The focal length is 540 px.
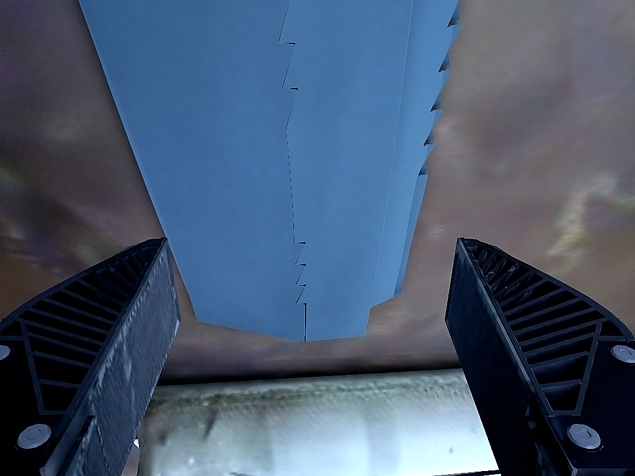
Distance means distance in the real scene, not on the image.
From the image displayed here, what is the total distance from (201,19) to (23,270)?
0.22m

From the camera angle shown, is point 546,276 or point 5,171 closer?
point 546,276

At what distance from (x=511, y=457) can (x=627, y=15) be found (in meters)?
0.24

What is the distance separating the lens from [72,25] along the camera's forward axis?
22.4 centimetres

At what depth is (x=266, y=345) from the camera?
456mm

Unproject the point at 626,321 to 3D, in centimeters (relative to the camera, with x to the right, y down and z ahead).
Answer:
(29.1, 7.9, 51.0)

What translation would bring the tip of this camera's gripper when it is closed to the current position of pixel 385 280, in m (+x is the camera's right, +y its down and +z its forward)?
(0.050, 0.023, 0.232)

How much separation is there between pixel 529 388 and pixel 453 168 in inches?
9.53

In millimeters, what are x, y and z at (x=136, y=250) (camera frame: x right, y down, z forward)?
(-44, 3, 132)

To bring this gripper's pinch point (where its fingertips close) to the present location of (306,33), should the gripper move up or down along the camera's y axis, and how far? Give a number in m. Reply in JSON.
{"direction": "up", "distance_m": 0.085}

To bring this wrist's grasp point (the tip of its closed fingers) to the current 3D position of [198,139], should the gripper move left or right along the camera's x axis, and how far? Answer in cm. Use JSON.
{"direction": "left", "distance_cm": 5.5}

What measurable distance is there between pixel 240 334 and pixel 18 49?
0.27 meters

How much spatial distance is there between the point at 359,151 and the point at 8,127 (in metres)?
0.17

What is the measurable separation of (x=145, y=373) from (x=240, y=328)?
0.924 feet

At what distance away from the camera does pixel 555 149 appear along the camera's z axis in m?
0.32

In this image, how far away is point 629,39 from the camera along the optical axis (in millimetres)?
265

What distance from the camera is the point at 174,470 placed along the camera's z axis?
42.4 centimetres

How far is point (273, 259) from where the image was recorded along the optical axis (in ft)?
1.05

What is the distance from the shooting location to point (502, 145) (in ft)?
1.02

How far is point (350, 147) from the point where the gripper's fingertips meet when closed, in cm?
11.6

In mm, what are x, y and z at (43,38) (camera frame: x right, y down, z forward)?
(-115, -84, 227)

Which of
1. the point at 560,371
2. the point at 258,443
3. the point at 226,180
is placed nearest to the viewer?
the point at 560,371

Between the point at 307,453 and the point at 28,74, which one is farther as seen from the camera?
the point at 307,453

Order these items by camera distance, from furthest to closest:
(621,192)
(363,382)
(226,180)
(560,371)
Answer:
(363,382) > (621,192) > (226,180) > (560,371)

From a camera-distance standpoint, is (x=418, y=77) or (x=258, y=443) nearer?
(x=418, y=77)

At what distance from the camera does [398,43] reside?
0.709ft

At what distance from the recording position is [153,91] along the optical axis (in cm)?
24.0
